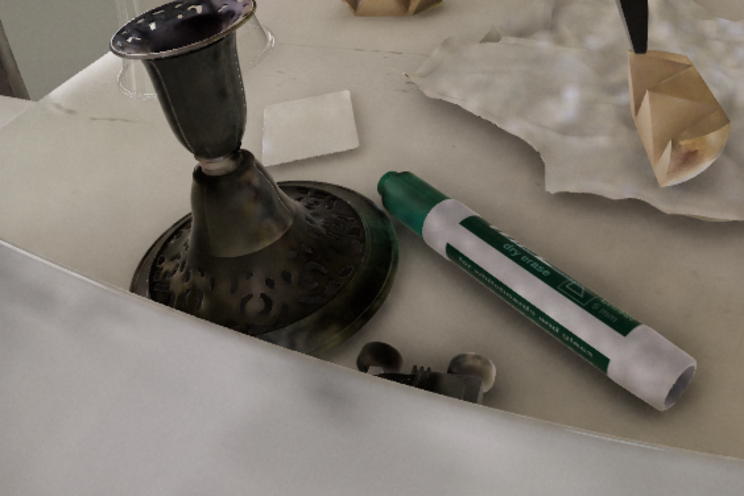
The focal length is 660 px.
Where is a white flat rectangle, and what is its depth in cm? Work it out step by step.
Pixel: (329, 127)
Endpoints: (264, 136), (354, 118)
Apparent size = √((354 - 264)² + (136 - 118)²) = 92 px
Real size ≈ 4.0 cm
Distance from the camera = focal length · real size / apparent size = 660 · 4.0 / 92 = 28.7 cm
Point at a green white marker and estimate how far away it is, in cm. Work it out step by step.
Pixel: (484, 256)
Endpoints: (539, 327), (572, 278)
Apparent size = √((572 - 539)² + (327 - 278)²) = 59 px
Real size ≈ 1.6 cm
Distance from the camera = focal length · real size / apparent size = 660 · 1.6 / 59 = 17.9 cm
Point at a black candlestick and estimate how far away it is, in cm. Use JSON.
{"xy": [202, 54], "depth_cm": 15.4}
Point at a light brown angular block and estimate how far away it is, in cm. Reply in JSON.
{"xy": [686, 110], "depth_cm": 21.7}
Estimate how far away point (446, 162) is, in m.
0.254
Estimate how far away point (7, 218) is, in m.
0.243
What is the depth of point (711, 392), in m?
0.160
